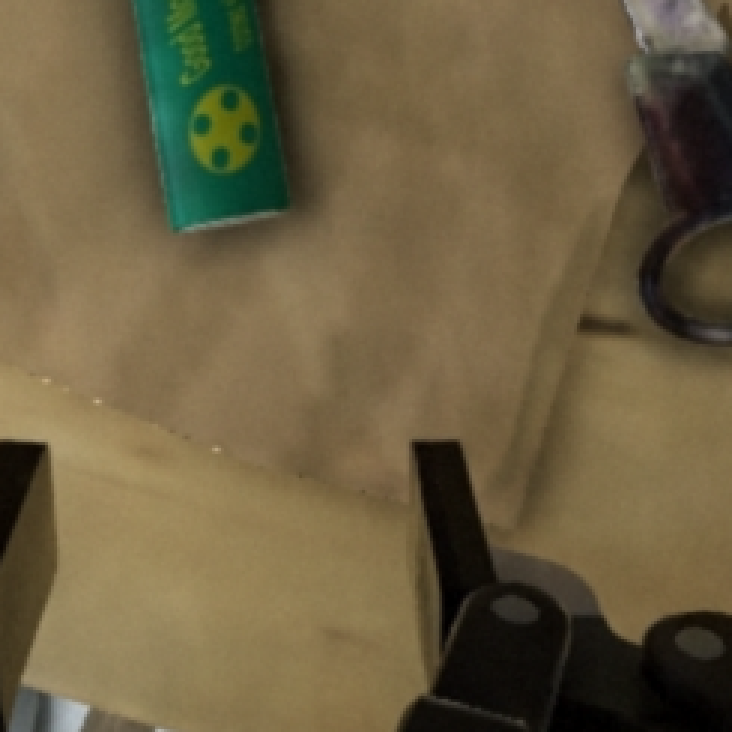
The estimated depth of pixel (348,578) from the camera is 262 millimeters.
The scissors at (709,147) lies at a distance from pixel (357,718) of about 137 millimeters.
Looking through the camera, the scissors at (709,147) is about 260 millimeters away.
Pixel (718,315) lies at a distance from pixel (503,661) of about 151 millimeters.
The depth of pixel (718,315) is 267 millimeters.
